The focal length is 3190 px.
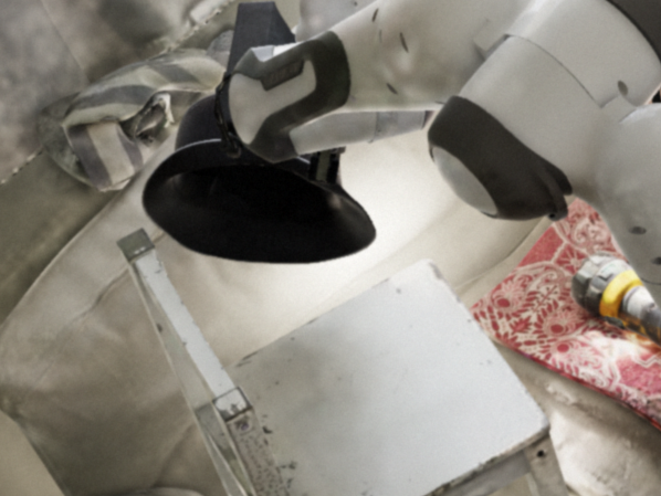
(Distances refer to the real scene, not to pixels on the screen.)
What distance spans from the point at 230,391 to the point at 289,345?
1.118 ft

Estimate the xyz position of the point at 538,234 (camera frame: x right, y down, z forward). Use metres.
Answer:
(0.226, -0.014, 3.458)

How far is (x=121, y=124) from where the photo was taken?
3326 millimetres

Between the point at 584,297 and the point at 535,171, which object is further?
the point at 584,297

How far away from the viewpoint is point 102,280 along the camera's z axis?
129.13 inches

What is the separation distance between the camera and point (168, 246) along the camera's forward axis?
129.16 inches

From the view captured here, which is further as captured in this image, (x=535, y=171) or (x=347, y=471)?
(x=347, y=471)

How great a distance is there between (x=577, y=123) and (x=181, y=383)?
3.053 ft

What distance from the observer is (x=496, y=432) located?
3.104 metres

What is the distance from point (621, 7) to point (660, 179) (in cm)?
14.2

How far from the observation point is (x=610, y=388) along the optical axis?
129.18 inches

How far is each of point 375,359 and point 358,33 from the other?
0.724 m

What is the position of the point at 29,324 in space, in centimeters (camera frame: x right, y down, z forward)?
(-31.0, 7.8, 328.2)

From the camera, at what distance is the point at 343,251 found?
3.222 m

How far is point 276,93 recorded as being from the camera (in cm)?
264.9

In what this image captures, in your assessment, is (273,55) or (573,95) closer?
(573,95)

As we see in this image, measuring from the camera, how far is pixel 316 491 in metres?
3.110
